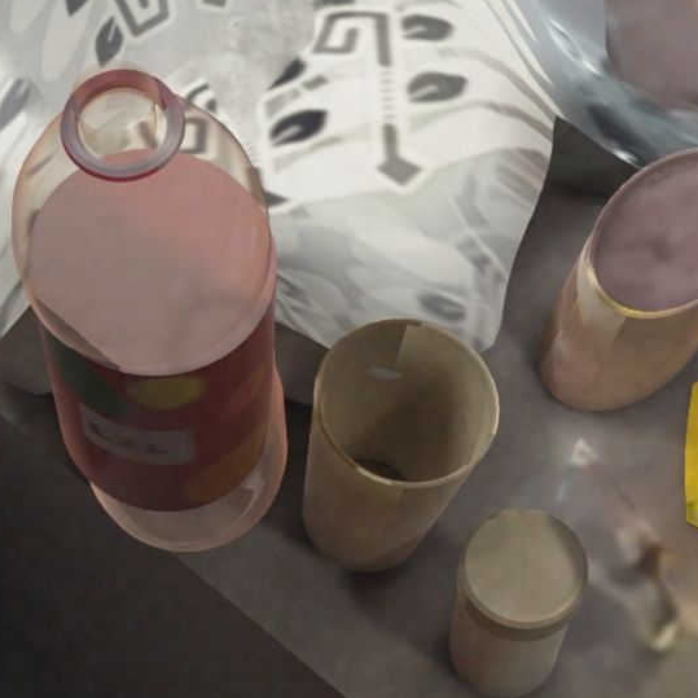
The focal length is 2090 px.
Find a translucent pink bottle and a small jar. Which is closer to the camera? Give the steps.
Translucent pink bottle: pixel (157, 262), depth ≈ 63.3 cm
Small jar: pixel (513, 602), depth ≈ 76.5 cm
Compare the depths: 63.3 < 76.5
Closer to the camera: translucent pink bottle
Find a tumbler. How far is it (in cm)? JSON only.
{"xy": [402, 465], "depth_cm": 87.4}
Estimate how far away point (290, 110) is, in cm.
82.5
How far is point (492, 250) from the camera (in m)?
0.844
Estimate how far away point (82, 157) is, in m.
0.610
